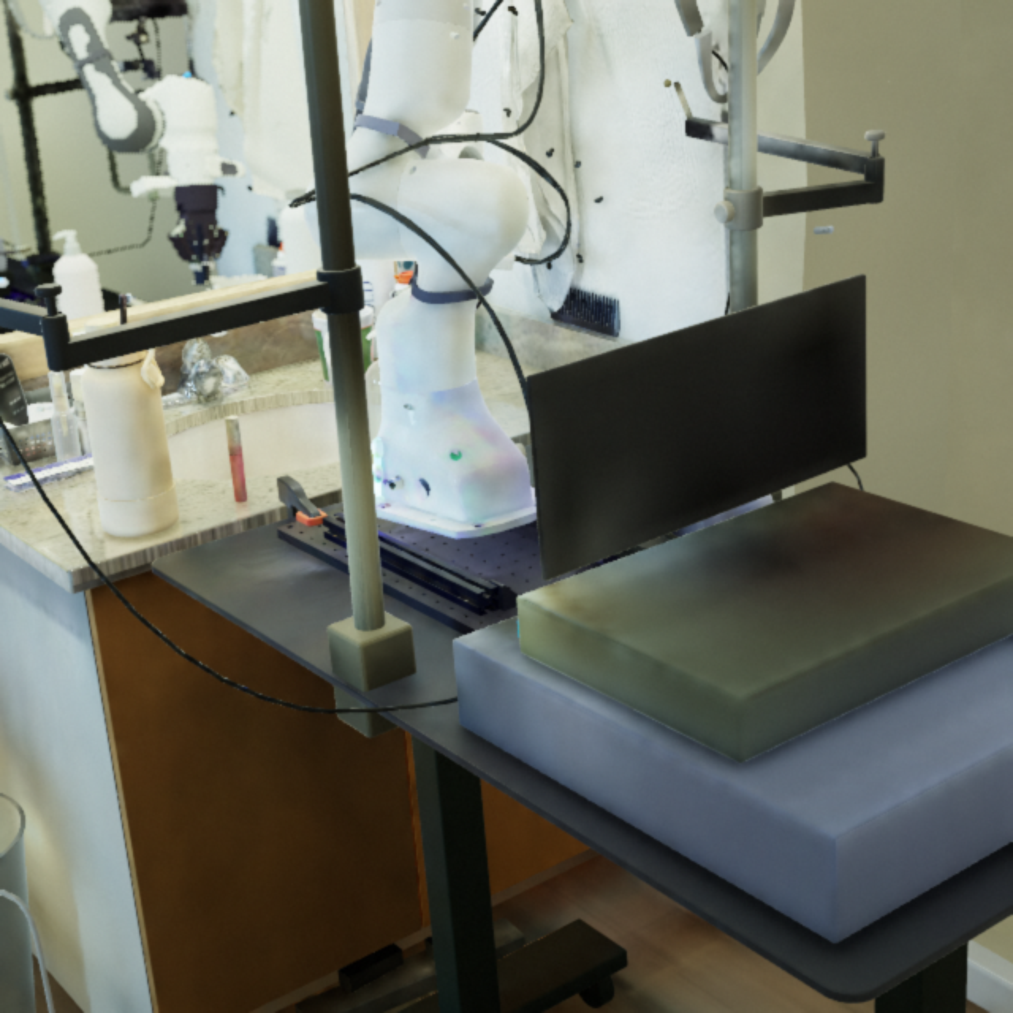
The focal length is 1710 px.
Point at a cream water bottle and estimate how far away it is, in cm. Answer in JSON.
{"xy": [124, 417], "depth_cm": 201.0}
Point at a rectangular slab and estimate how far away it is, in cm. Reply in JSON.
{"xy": [755, 825], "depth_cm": 127.0}
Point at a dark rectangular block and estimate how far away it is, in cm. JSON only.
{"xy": [681, 614], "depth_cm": 143.8}
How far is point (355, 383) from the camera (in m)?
1.589
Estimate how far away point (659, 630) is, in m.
1.412
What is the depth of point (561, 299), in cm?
252.0
